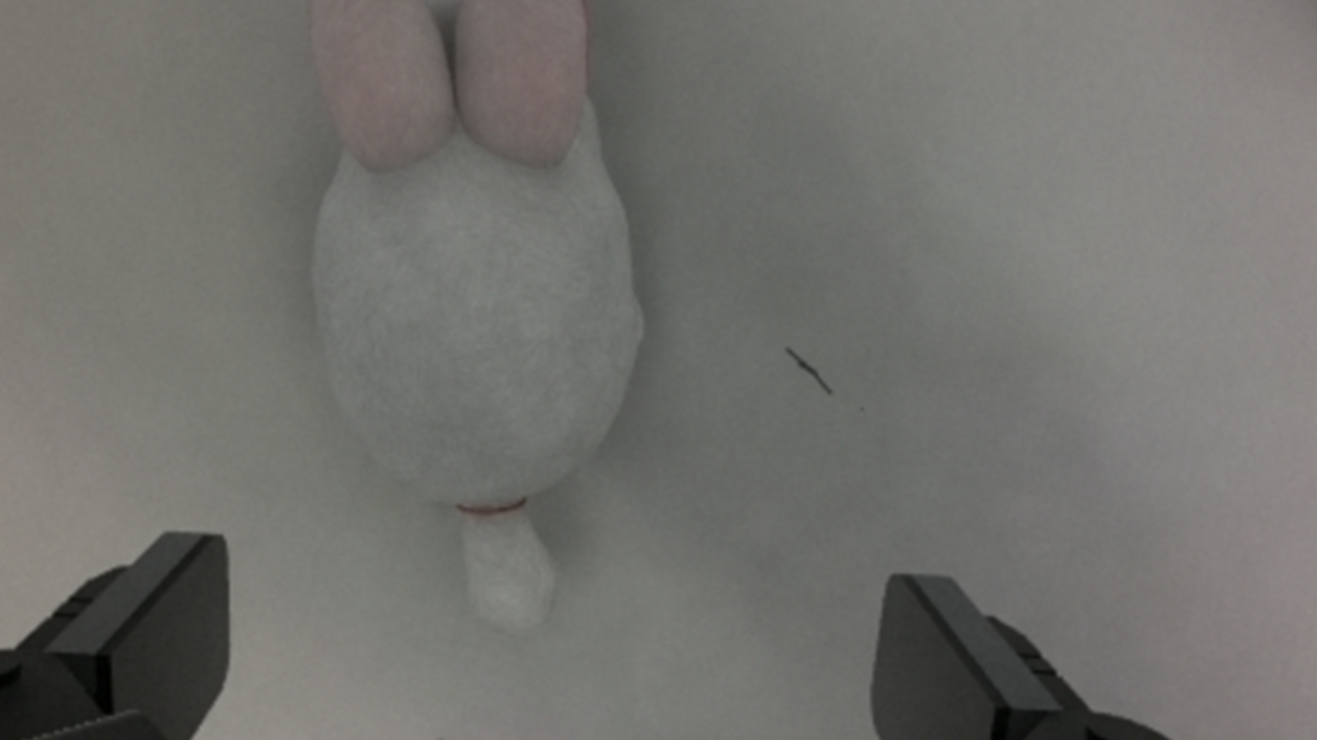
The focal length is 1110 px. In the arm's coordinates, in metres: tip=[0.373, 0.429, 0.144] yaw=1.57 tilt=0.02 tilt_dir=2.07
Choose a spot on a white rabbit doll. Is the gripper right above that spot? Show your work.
White rabbit doll: at (502, 354)
Spot straight below the gripper: (555, 416)
Error right in the picture ≈ -0.012 m
Error up in the picture ≈ 0.015 m
Picture right, in the arm's axes = (cos(yaw), sin(yaw)) = (cos(1.57), sin(1.57)) = (0.001, 1.000)
Picture up, in the arm's axes = (-sin(yaw), cos(yaw)) = (-1.000, 0.001)
Move = error right × picture right + error up × picture up = -0.012 × (0.001, 1.000) + 0.015 × (-1.000, 0.001) = (-0.015, -0.012) m
New position = tip + move = (0.373, 0.429) + (-0.015, -0.012) = (0.358, 0.417) m
Distance to move = √((-0.015)² + (-0.012)²) = 0.019 m
Lined up (within 0.02 m)? 0.019 < 0.02, so yes
